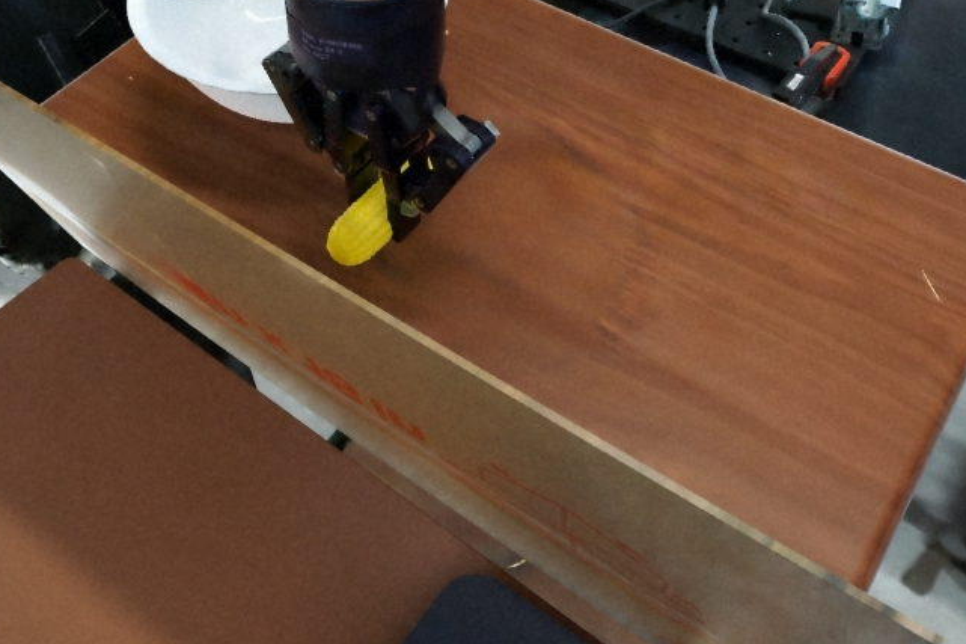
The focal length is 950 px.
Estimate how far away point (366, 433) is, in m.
0.59
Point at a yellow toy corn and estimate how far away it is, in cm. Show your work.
Position in the image: (357, 237)
Edge pixels: (348, 208), (384, 244)
Apparent size = √((384 − 348)² + (244 − 208)²) = 51 px
True size ≈ 2.9 cm
Distance = focal length × true size ÷ apparent size = 950 × 2.9 ÷ 51 = 54.0 cm
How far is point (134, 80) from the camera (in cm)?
67.1
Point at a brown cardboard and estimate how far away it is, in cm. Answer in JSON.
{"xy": [174, 234], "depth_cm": 45.1}
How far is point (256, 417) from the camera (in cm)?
63.8
